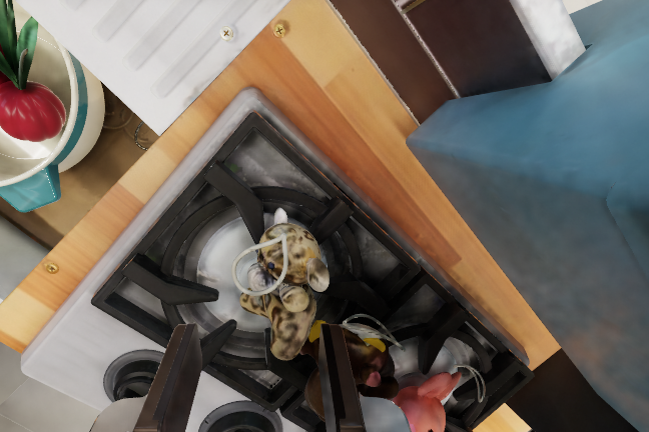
Should the hand be moved left or right to match up with the leopard plush toy at x=294, y=311? Answer: right
What is the distance that the fingertips are from the point at x=186, y=173? (in cm) Answer: 9.7
Looking at the image, is the radish at x=9, y=101 situated on the gripper's left or right? Answer: left
Aligning with the point at x=71, y=33. Lateral correction? Vertical correction? (in cm) Count right and up as positive. Answer: [-9.6, 10.9]
